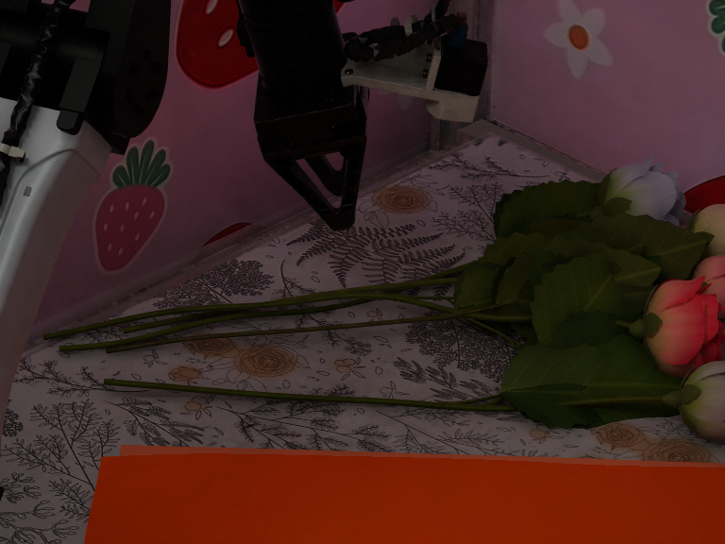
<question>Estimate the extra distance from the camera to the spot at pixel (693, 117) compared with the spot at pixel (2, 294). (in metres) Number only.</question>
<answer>0.57</answer>
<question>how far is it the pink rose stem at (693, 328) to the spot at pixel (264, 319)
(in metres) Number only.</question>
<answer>0.29</answer>
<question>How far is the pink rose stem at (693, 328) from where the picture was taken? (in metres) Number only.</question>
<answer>1.84</answer>
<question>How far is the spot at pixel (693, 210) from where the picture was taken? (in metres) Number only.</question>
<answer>2.10</answer>
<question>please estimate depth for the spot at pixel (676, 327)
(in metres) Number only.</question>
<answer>1.84</answer>
